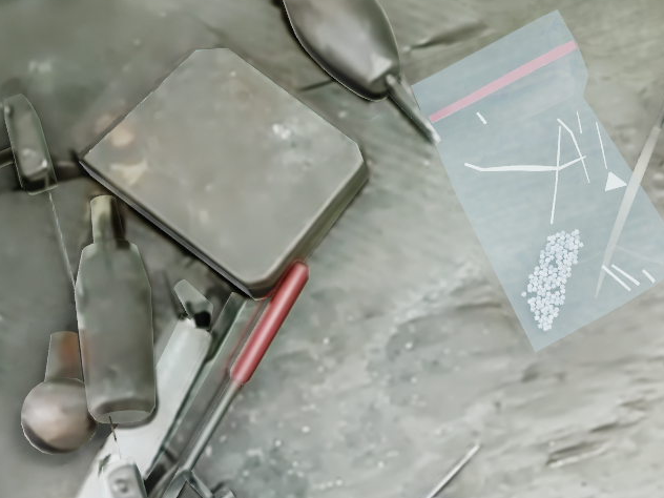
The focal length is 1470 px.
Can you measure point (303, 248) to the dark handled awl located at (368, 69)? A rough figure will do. Approximately 0.06 metres
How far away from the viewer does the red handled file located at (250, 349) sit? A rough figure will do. Approximately 0.49 metres
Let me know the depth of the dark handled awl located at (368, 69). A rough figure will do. Approximately 0.50 metres
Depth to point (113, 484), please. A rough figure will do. Approximately 0.47 metres
